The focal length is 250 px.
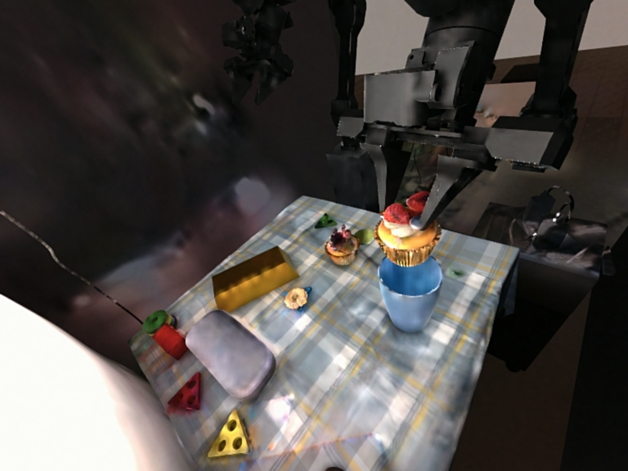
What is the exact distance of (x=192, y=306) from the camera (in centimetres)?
50.2

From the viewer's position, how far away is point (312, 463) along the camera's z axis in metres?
0.28

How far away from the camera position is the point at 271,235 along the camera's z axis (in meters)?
0.61

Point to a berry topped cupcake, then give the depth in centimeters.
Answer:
(335, 244), 45.3 centimeters

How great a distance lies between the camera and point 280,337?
0.41 m

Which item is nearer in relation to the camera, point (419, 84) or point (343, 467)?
point (419, 84)

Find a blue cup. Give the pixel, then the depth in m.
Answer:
(411, 307), 0.301 m

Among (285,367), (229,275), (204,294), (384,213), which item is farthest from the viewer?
(204,294)

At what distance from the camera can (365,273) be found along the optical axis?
1.499 feet

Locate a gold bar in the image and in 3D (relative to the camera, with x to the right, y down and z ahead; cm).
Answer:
[227,289], at (-15.5, 9.8, 45.0)

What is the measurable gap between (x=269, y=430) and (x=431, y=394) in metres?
0.20

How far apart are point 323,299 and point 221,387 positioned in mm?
202

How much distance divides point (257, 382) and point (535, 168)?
69.9 cm

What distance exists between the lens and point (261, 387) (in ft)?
1.13

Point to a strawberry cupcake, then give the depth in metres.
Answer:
[402,231], 0.246 metres

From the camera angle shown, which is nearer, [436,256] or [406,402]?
[406,402]

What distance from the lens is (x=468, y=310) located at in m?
0.36

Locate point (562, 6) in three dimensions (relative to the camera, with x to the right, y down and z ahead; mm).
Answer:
(335, -308, 336)

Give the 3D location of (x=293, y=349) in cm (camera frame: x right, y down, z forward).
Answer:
(-3.2, 17.6, 38.6)

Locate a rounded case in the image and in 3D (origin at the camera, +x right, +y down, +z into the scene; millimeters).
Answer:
[228,342], at (-129, 162, 379)

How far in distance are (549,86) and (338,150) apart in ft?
1.85

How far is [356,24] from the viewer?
2.236 feet

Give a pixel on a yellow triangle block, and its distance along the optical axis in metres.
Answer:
[235, 434], 0.315 metres
